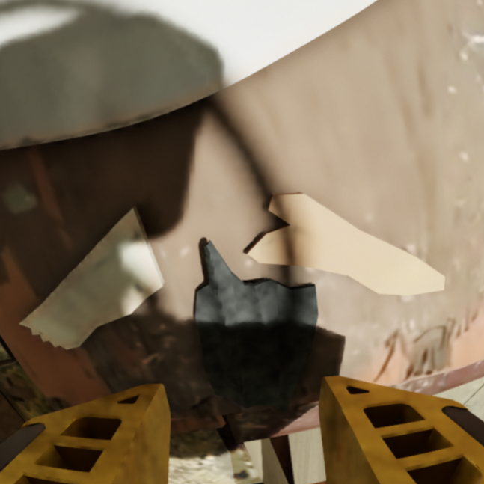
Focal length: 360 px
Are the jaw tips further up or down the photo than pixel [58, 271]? down
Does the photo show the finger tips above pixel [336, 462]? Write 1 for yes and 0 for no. 1
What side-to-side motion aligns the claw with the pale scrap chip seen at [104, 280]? 34 millimetres left
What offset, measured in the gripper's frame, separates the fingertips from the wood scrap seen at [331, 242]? 20 millimetres right, 40 millimetres up, 6 millimetres forward
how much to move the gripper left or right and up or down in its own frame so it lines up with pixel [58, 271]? 47 millimetres left, 32 millimetres up
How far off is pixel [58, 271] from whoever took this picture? about 84 millimetres
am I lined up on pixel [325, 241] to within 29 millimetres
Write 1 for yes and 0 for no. 0
